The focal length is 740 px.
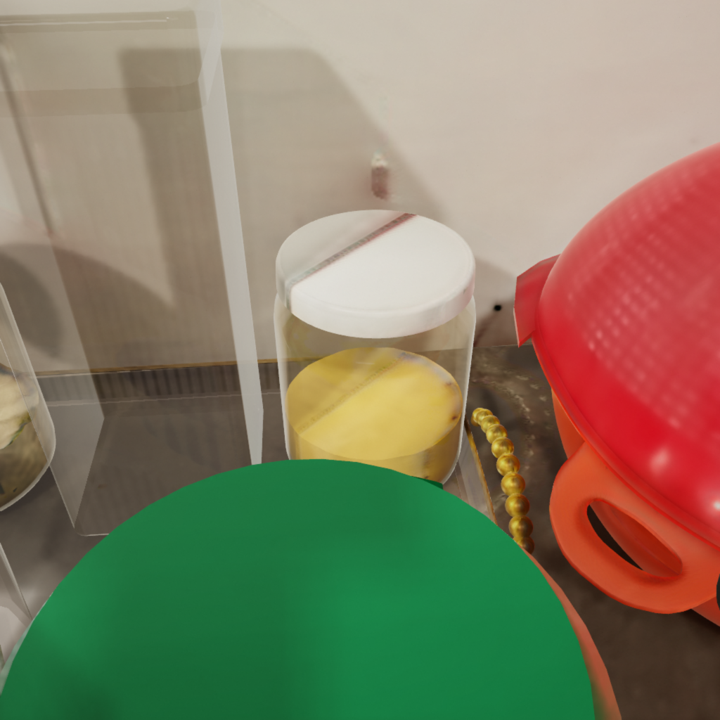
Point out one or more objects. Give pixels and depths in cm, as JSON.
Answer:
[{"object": "orange bowl", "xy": [676, 588], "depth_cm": 25.0}]

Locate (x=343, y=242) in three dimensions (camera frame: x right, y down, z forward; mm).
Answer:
(-8, -58, 368)

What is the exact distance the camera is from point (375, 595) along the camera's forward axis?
0.237 ft

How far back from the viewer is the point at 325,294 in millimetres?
333

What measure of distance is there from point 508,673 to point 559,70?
41.4cm

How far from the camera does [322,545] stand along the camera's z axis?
77mm

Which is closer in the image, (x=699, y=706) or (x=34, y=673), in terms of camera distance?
(x=34, y=673)

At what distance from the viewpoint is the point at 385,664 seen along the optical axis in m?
0.067

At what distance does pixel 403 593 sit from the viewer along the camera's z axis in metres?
0.072

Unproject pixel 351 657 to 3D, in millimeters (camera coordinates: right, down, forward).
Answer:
(-1, 27, 67)

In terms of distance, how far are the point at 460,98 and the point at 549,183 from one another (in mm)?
83

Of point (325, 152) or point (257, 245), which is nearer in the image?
point (325, 152)

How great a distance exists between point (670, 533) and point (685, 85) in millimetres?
288

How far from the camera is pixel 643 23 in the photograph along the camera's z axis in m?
0.407

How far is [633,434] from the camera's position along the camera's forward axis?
0.920 feet

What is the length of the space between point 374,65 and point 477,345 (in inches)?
8.54

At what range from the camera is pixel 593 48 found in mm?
412

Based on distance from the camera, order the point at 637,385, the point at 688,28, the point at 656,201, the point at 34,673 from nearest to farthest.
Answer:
1. the point at 34,673
2. the point at 637,385
3. the point at 656,201
4. the point at 688,28
